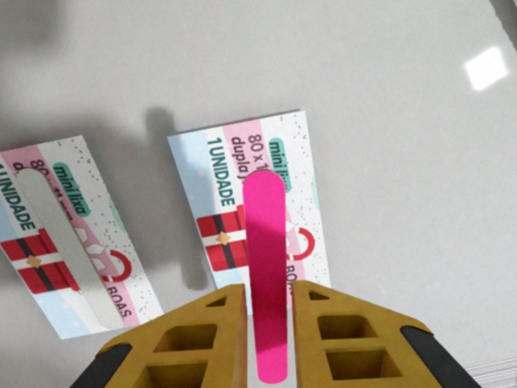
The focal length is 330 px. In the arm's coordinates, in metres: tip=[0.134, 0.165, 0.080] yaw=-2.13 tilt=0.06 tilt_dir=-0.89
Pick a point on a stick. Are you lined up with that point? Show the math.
Stick: at (52, 205)
Going straight down, the gripper lands at: (265, 216)
Gap right in the image ≈ -0.080 m
Gap up in the image ≈ 0.010 m
Image right, in the arm's axes = (cos(yaw), sin(yaw)) = (cos(-2.13), sin(-2.13)) = (-0.531, -0.848)
Image up, in the arm's axes = (-sin(yaw), cos(yaw)) = (0.848, -0.531)
Move = gap right · image right + gap up · image up = -0.080 · (-0.531, -0.848) + 0.010 · (0.848, -0.531) = (0.051, 0.063) m
Goal = tip + move = (0.134, 0.165) + (0.051, 0.063) = (0.185, 0.228) m
Distance to move = √(0.051² + 0.063²) = 0.081 m
Lined up (within 0.02 m)? 0.081 ≥ 0.02, so no
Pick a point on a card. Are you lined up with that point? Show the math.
Card: at (124, 265)
Going straight down, the gripper lands at: (265, 216)
Gap right in the image ≈ -0.061 m
Gap up in the image ≈ -0.020 m
Image right, in the arm's axes = (cos(yaw), sin(yaw)) = (cos(-2.13), sin(-2.13)) = (-0.531, -0.848)
Image up, in the arm's axes = (-sin(yaw), cos(yaw)) = (0.848, -0.531)
Move = gap right · image right + gap up · image up = -0.061 · (-0.531, -0.848) + (-0.020) · (0.848, -0.531) = (0.015, 0.062) m
Goal = tip + move = (0.134, 0.165) + (0.015, 0.062) = (0.149, 0.227) m
Distance to move = √(0.015² + 0.062²) = 0.064 m
Lined up (within 0.02 m)? 0.064 ≥ 0.02, so no
